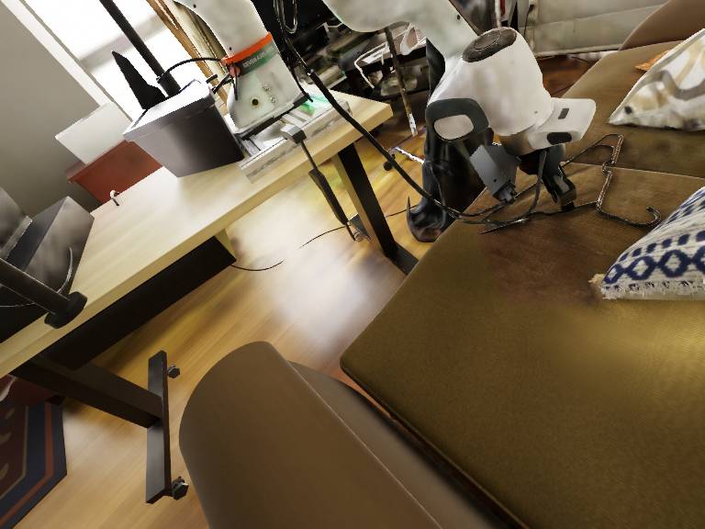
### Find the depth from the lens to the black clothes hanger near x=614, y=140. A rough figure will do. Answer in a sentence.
The estimated depth of the black clothes hanger near x=614, y=140 from the camera is 29 in.

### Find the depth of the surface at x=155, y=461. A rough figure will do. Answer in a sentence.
The estimated depth of the surface at x=155, y=461 from the camera is 43 in.

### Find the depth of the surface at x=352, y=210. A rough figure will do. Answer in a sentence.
The estimated depth of the surface at x=352, y=210 from the camera is 71 in.

